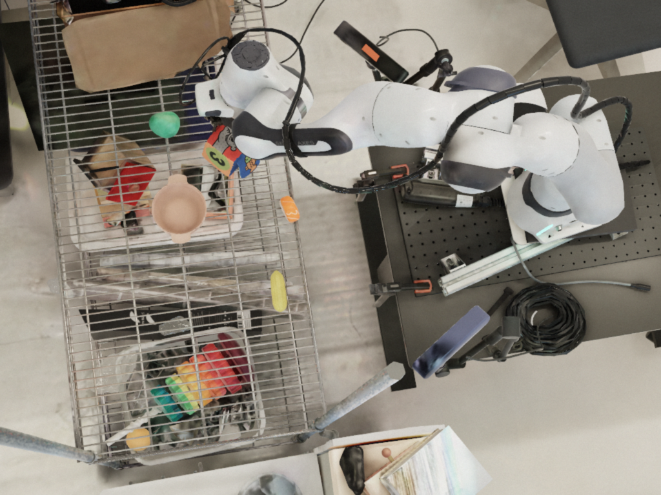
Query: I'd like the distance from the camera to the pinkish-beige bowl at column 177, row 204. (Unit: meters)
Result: 2.42 m
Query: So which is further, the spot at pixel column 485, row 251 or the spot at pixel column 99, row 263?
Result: the spot at pixel column 99, row 263
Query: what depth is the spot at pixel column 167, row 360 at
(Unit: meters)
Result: 2.81 m
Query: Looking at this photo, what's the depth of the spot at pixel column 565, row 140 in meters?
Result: 1.84 m
